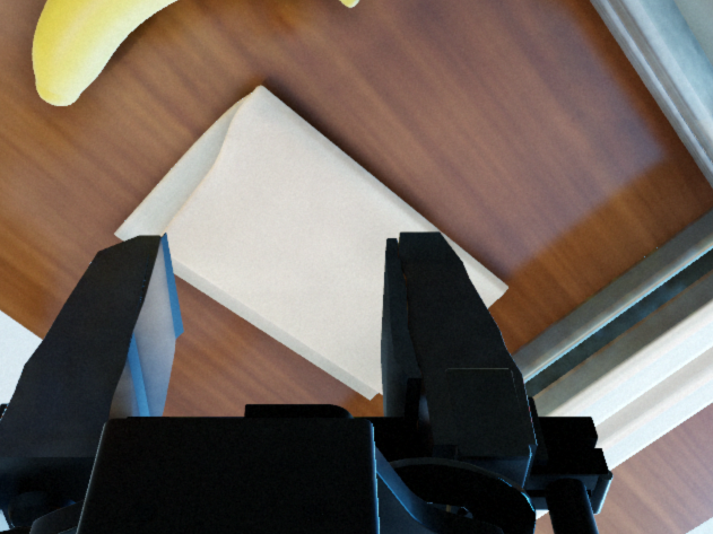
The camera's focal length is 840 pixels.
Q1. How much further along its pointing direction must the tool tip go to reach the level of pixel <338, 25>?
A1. 0.104 m

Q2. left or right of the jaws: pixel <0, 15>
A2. Left

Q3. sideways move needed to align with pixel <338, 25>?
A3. 0.013 m right

